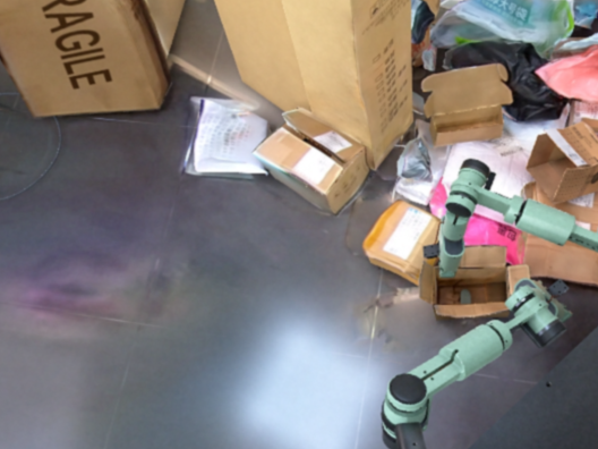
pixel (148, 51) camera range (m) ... 2.03
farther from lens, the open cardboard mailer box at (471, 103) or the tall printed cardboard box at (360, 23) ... open cardboard mailer box
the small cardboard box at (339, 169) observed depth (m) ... 1.84
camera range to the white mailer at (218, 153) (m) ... 2.05
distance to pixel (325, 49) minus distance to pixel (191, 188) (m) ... -0.48
